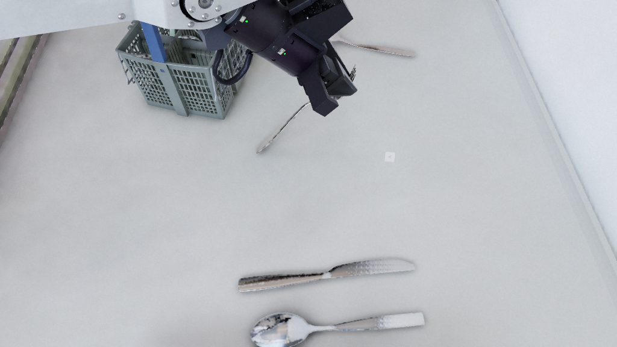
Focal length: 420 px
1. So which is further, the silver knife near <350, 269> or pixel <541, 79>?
Pixel <541, 79> is the farther one.
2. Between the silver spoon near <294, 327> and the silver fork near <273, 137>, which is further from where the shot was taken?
The silver fork, it's more distant.
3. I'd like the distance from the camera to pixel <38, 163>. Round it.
Estimated at 65 cm.
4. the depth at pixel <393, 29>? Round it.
Roughly 80 cm.
